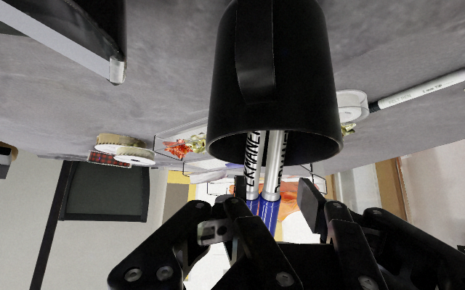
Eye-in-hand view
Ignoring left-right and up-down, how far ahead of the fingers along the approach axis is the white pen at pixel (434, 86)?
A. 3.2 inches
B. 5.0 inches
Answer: A. 3.2 inches
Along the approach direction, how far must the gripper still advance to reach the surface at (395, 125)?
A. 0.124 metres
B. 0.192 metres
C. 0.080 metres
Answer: B. 0.192 metres
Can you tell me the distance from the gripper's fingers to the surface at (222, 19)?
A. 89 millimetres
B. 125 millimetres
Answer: B. 125 millimetres
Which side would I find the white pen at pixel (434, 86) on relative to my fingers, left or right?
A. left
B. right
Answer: B. right
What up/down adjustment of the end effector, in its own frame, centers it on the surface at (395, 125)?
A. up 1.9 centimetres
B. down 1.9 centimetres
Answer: A. up 1.9 centimetres
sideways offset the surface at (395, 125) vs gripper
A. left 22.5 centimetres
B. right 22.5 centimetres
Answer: B. right 22.5 centimetres
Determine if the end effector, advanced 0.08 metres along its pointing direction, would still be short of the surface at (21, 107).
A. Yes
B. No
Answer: A. Yes
